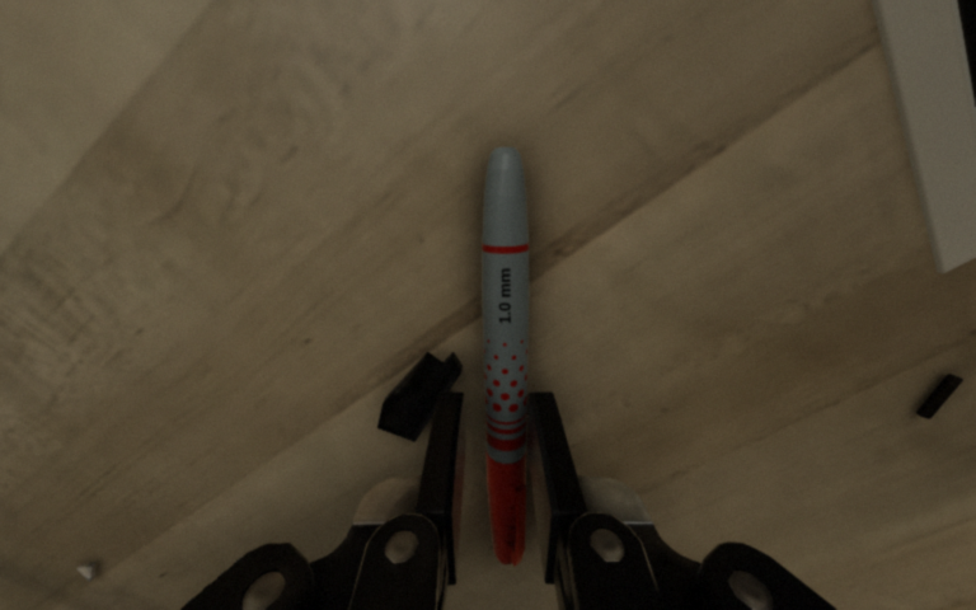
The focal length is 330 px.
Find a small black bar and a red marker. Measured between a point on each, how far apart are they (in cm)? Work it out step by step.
Small black bar: at (930, 407), depth ≈ 10.2 cm
Red marker: at (500, 408), depth ≈ 9.2 cm
Gap across the image ≈ 13.4 cm
Depth gap = 10.2 − 9.2 = 1.0 cm
Straight-line distance = √(gap across the image² + depth gap²) = √(13.4² + 1.0²) = 13.4 cm
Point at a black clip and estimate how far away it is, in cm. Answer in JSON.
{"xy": [420, 386], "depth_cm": 9.8}
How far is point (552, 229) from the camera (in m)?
0.087
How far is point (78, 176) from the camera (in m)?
0.083
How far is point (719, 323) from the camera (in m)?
0.096
